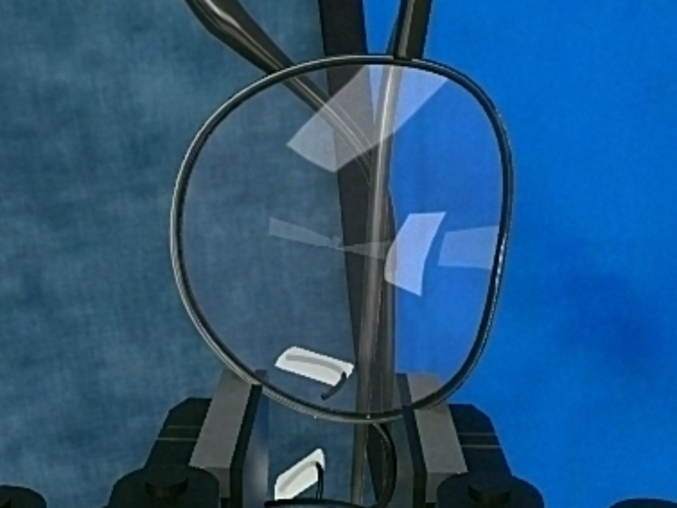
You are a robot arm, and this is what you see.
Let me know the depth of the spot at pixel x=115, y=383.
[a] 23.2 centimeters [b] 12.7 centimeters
a
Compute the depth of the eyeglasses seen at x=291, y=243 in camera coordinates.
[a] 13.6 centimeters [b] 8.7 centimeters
a
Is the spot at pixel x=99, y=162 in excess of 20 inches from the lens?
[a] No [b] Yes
a
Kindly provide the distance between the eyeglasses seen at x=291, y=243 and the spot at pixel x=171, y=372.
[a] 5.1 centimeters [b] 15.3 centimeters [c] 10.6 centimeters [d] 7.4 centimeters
c
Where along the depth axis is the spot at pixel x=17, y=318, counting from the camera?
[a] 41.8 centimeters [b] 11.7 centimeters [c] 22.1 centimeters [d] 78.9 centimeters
c
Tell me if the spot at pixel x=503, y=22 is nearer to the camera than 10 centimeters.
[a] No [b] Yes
a
